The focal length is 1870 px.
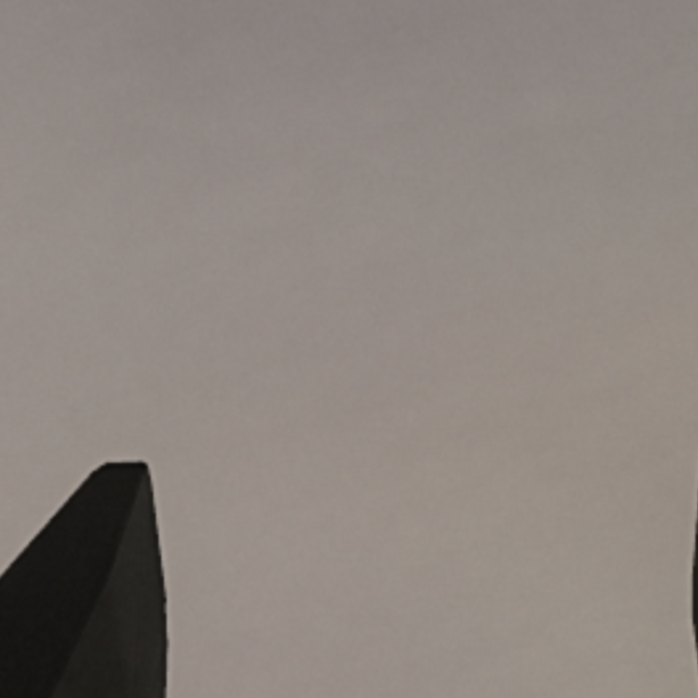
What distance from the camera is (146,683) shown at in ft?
0.366

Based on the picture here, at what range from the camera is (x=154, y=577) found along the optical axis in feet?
0.380

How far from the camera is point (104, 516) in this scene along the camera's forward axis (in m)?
0.104

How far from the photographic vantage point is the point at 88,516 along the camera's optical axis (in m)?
0.105

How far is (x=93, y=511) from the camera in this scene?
10.5 centimetres

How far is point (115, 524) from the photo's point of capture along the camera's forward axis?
103mm

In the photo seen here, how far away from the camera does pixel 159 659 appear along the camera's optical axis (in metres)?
0.118

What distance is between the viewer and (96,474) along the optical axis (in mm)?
111

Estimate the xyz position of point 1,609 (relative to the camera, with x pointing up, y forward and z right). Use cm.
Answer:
(-1.3, 9.3, -1.7)

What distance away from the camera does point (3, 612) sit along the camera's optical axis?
0.093 meters

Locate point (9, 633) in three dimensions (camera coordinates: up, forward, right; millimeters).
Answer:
(-13, 90, -16)
